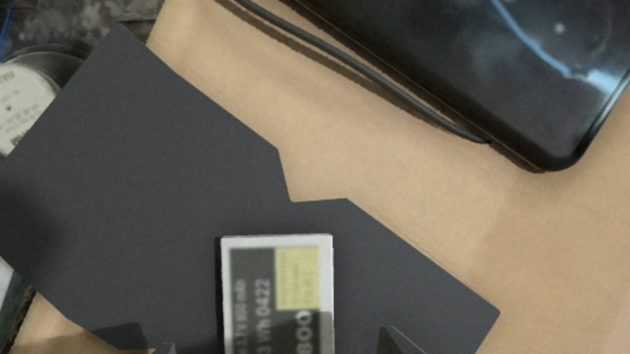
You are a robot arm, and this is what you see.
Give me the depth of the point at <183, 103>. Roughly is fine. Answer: About 13 cm.
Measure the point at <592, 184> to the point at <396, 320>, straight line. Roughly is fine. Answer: About 8 cm.
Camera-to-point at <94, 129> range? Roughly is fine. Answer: About 13 cm.
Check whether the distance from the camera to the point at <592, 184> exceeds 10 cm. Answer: Yes.
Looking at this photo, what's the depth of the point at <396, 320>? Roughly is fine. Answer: About 14 cm.
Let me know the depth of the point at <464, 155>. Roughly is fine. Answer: About 14 cm.
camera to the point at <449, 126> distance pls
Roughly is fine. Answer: About 14 cm.
